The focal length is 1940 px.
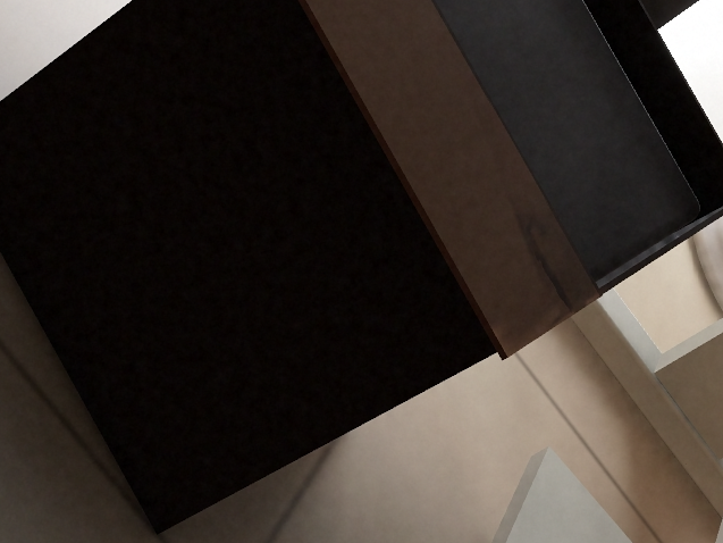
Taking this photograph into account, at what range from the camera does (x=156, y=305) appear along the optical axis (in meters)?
1.255

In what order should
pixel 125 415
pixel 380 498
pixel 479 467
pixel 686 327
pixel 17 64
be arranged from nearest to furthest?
1. pixel 125 415
2. pixel 17 64
3. pixel 380 498
4. pixel 479 467
5. pixel 686 327

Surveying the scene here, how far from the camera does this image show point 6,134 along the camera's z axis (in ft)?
4.205

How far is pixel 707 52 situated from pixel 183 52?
136.5cm

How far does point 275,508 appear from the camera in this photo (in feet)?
4.616

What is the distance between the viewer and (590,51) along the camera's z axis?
4.325 ft

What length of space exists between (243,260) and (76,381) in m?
0.168

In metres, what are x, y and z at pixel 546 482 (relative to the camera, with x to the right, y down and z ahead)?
(0.149, 0.170, 1.570)

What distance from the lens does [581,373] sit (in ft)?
6.020

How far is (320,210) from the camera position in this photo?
1.177 m

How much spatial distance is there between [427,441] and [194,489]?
0.356 m

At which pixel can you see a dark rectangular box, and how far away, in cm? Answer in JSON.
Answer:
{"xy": [305, 230], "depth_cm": 118.5}

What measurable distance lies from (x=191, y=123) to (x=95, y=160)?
8.1 centimetres

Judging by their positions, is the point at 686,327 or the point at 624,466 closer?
the point at 624,466

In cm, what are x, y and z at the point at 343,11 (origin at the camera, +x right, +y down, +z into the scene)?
(-1.0, -13.7, 102.6)

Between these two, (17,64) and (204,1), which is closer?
(204,1)

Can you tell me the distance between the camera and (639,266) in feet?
3.798

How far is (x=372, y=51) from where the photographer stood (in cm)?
103.1
